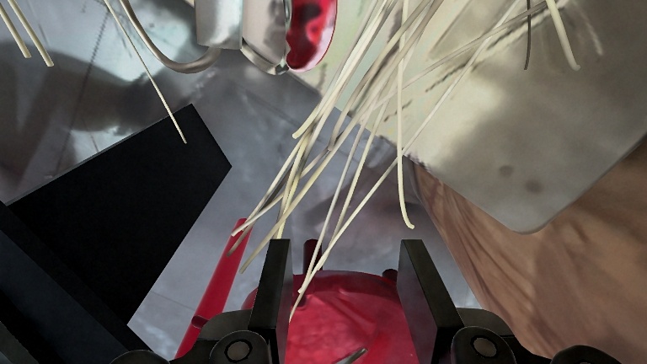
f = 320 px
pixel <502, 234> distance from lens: 30.4 cm.
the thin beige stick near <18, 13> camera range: 12.9 cm.
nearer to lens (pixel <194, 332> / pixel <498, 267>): Pixel <498, 267>.
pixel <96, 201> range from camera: 30.2 cm.
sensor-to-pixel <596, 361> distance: 6.4 cm.
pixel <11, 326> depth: 19.9 cm.
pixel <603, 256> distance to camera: 21.4 cm.
